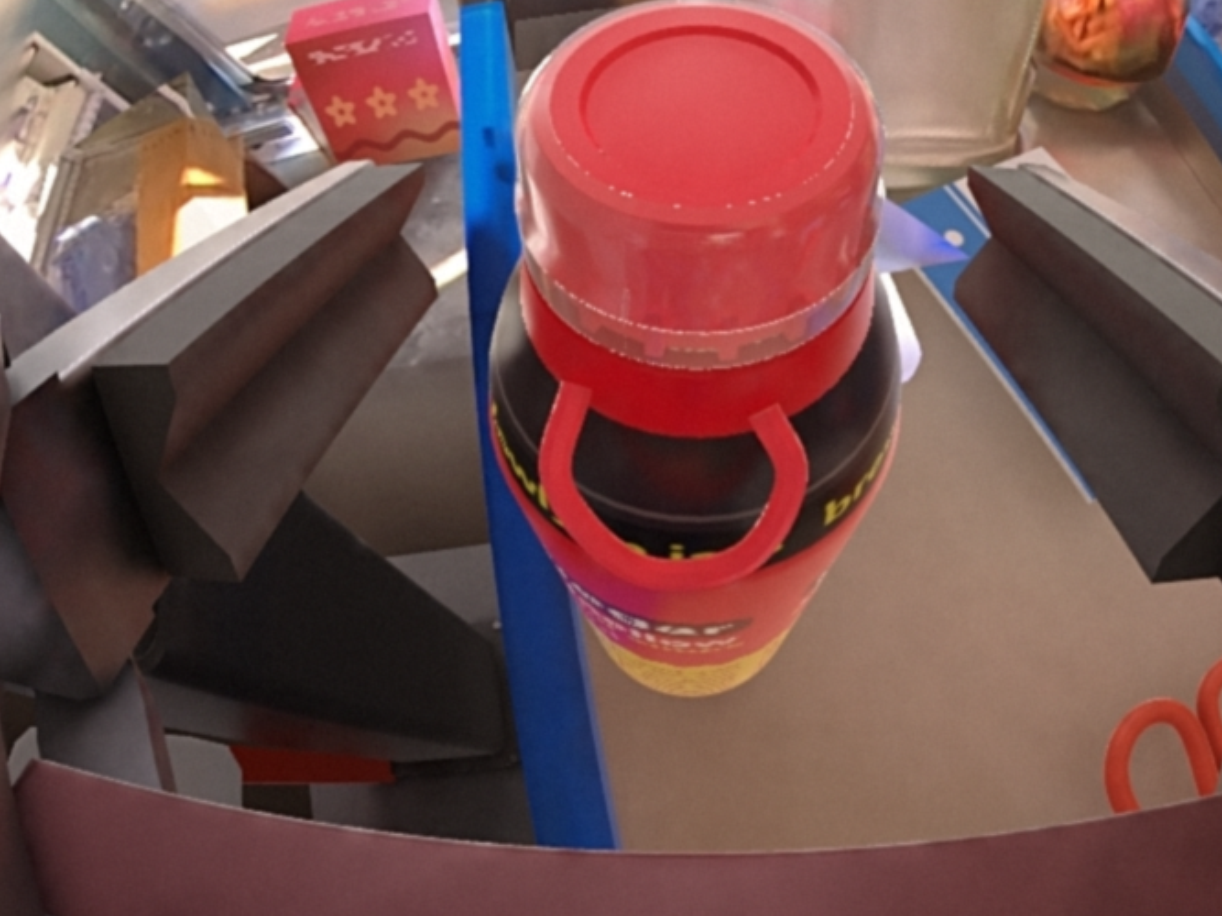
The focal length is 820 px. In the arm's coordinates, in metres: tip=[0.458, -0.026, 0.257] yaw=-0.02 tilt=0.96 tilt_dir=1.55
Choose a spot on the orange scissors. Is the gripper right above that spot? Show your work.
Orange scissors: pixel (1210, 744)
Spot straight below the gripper: (690, 599)
Offset right in the picture ≈ 0.241 m
Offset up in the picture ≈ -0.084 m
Picture right, in the arm's axes = (cos(yaw), sin(yaw)) = (cos(-0.02), sin(-0.02)) = (1.000, -0.020)
Picture up, in the arm's axes = (-sin(yaw), cos(yaw)) = (0.020, 1.000)
Move = offset right × picture right + offset up × picture up = 0.241 × (1.000, -0.020) + (-0.084) × (0.020, 1.000) = (0.239, -0.089) m
Target = tip + move = (0.458, -0.026) + (0.239, -0.089) = (0.697, -0.115) m
Distance to move = √(0.239² + (-0.089)²) = 0.255 m
Lined up (within 0.02 m)? 0.255 ≥ 0.02, so no
